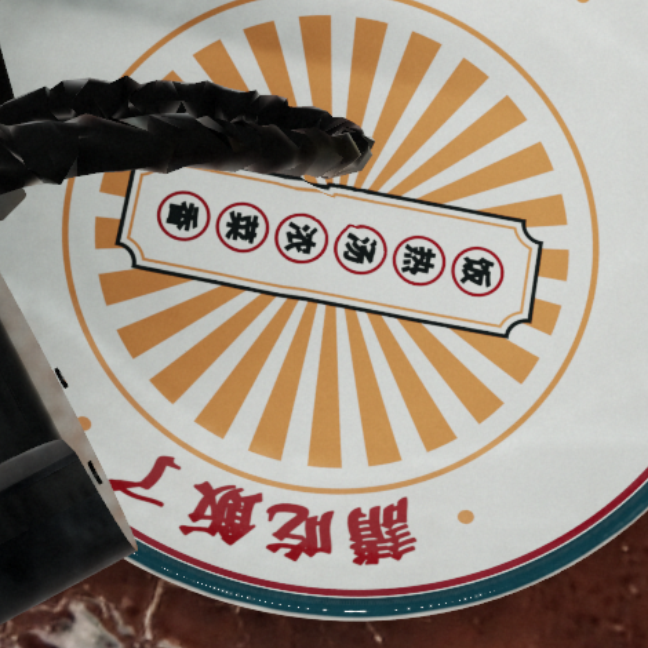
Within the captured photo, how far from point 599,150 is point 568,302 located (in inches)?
1.35

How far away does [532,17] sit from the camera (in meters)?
0.454

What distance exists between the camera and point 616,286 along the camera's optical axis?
0.442 meters

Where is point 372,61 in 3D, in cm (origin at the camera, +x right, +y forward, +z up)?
(1.1, 45.1, 5.7)

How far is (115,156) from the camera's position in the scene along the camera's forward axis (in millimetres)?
279

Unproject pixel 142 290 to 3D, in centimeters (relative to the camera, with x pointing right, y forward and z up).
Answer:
(-3.7, 43.3, 0.7)

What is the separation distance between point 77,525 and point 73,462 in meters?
0.010

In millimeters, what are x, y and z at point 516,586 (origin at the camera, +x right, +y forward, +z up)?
(38, 414, -51)

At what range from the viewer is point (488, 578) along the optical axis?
1.358ft

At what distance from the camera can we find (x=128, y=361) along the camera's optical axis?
1.405ft

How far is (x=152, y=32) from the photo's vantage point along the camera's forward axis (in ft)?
1.461

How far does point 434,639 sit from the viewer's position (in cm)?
43.1

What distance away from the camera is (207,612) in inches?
16.82

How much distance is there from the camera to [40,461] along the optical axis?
260 mm
